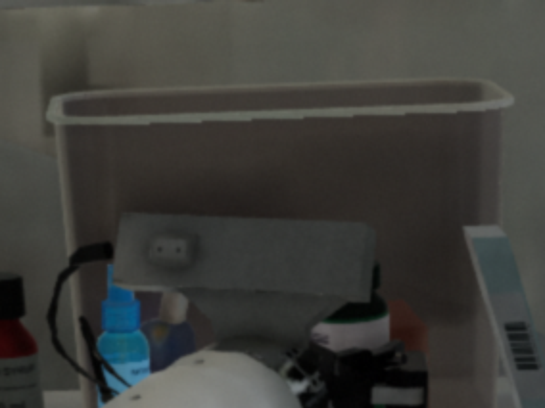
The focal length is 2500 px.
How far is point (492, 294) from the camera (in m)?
1.435
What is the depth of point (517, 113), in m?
1.667
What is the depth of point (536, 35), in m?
1.657
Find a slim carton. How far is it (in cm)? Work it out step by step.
Pixel: (488, 269)
Edges: (499, 350), (537, 339)
Apparent size = √((537 − 499)² + (350 − 339)²) = 40 px
Real size ≈ 2.3 cm
Distance from the camera = focal length × real size / apparent size = 2500 × 2.3 / 40 = 143.8 cm
